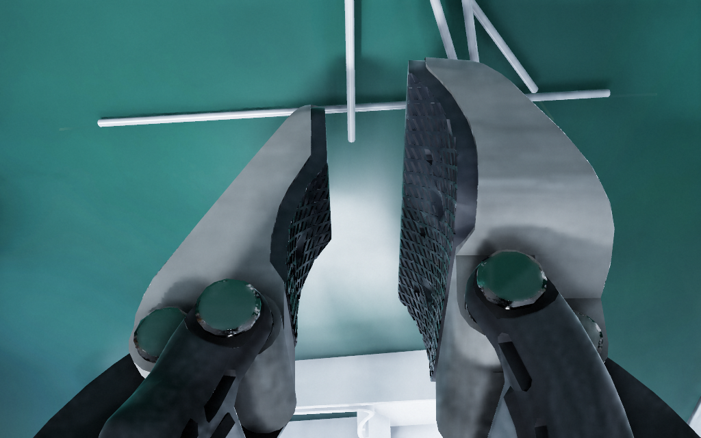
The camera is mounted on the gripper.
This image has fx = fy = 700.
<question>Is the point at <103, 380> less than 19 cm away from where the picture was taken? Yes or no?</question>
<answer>Yes.</answer>
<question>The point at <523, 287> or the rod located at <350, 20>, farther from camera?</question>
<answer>rod located at <350, 20></answer>
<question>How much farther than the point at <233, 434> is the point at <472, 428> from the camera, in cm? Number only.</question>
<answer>2.2</answer>
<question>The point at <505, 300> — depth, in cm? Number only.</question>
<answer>7.9</answer>
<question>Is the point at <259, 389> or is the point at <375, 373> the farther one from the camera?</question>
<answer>point at <375, 373></answer>
